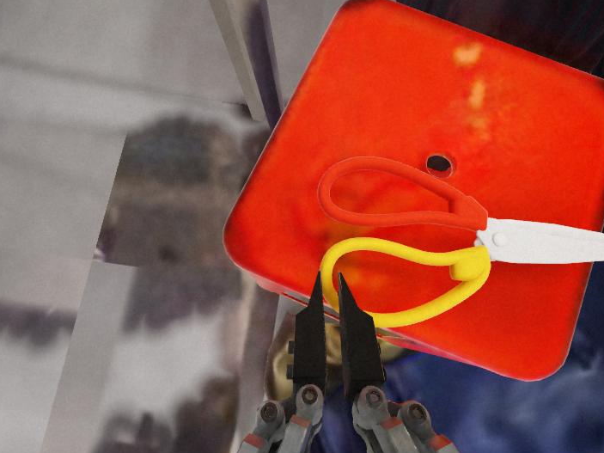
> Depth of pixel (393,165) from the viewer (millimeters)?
It's roughly 154 millimeters from the lens.
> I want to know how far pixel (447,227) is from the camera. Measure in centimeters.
The depth is 19.2 centimeters.
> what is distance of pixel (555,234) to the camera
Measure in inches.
Around 5.8 inches.
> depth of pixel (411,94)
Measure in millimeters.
The depth is 212 millimeters.
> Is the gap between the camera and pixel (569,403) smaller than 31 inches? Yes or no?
Yes
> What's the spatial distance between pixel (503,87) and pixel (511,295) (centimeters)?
Roughly 16.9 centimeters.
